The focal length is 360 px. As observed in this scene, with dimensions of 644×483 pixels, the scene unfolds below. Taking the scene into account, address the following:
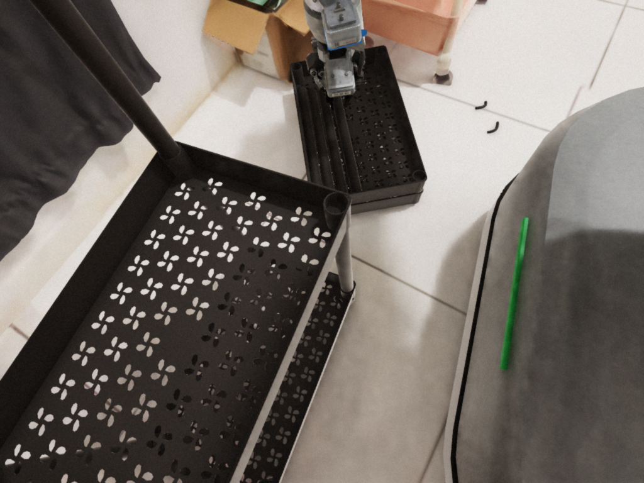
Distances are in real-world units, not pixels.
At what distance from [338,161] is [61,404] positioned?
498 mm

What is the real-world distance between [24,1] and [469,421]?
702mm

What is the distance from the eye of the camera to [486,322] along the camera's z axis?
0.414 meters

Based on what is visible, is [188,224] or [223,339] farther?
[188,224]

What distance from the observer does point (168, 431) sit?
27.6 centimetres

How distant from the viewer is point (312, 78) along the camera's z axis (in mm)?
753

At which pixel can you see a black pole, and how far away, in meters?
(106,73), 0.248 meters

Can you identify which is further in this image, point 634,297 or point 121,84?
point 634,297

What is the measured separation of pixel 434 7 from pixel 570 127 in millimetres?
540

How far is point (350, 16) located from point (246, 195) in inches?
9.87

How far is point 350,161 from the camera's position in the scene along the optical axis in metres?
0.628

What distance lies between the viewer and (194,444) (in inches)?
10.65

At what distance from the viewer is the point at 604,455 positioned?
255mm

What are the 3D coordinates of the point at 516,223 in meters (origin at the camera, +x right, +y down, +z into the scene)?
(0.219, -0.020, 0.404)

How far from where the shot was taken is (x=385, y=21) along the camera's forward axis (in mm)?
701

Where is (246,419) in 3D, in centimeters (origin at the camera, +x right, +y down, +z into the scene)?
(-5.7, 13.6, 27.4)

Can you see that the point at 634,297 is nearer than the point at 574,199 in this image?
Yes

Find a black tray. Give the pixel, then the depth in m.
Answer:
(377, 56), 0.707 m

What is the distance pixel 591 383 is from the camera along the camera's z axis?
0.898 feet
